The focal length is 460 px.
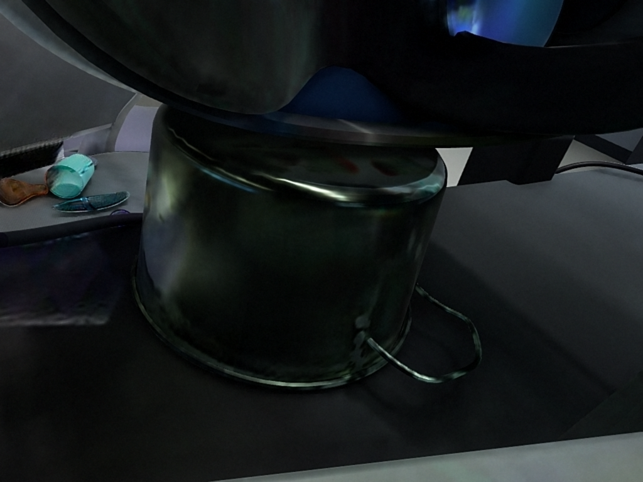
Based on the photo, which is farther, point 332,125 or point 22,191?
point 22,191

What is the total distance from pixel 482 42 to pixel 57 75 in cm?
69.4

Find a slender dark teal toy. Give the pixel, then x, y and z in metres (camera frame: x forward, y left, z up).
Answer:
(88, 201), at (0.605, 0.307, 0.053)

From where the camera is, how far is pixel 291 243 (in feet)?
0.334

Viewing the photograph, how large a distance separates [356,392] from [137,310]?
6.8cm

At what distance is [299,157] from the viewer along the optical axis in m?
0.109

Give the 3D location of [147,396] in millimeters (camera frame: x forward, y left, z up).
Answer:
(113, 43, -38)

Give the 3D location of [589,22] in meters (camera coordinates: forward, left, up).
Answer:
(0.144, -0.084, 0.068)

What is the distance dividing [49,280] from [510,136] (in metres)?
0.143

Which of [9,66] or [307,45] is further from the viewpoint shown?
[9,66]

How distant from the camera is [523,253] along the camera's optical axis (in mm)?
223

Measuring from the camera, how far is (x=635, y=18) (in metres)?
0.136

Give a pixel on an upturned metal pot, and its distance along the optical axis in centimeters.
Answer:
(255, 210), 9.9 centimeters

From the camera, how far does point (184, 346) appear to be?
123 millimetres

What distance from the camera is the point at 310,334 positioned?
115mm

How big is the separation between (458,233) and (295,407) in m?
0.138

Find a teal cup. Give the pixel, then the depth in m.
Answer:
[76,170], 0.619 m

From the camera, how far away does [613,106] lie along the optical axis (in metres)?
0.118

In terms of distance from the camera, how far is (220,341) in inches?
4.61

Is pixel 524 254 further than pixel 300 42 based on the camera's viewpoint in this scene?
Yes

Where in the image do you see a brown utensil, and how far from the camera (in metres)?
(10, 189), 0.586 metres
